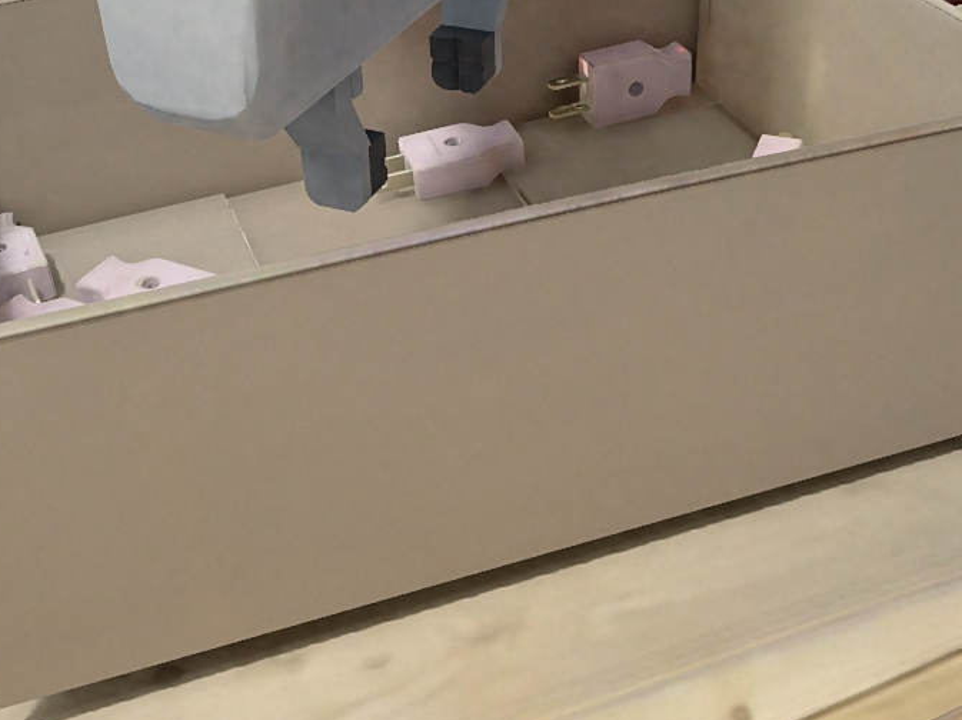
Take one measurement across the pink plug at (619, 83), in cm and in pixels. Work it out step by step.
Real size ≈ 2.9 cm
Opposite edges: (611, 47), (628, 119)
Apparent size = sqrt((628 - 611)^2 + (119 - 47)^2) = 74 px
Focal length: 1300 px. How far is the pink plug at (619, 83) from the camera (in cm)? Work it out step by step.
Depth = focal length * real size / apparent size = 1300 * 2.9 / 74 = 50.9 cm
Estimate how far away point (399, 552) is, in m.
0.31
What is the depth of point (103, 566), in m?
0.29
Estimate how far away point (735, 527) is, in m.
0.34
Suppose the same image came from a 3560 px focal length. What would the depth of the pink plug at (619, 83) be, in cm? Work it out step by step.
Depth = focal length * real size / apparent size = 3560 * 2.9 / 74 = 139.5 cm
